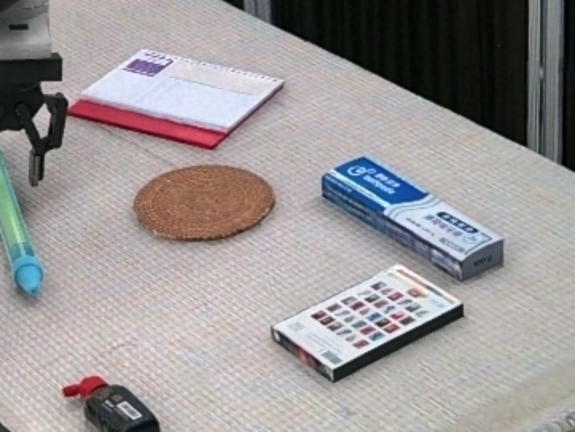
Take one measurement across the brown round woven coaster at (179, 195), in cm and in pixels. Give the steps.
Actual size: about 15.8 cm
Opposite edges: (134, 203), (275, 203)
Size in pixels = 275 - 134 = 141 px
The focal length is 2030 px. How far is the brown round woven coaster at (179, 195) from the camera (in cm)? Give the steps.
Depth = focal length * actual size / size in pixels = 2030 * 15.8 / 141 = 227.5 cm
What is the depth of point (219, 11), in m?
2.689
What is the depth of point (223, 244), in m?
2.195
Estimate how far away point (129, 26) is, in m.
2.678
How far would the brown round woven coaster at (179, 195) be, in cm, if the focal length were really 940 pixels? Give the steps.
Depth = focal length * actual size / size in pixels = 940 * 15.8 / 141 = 105.3 cm
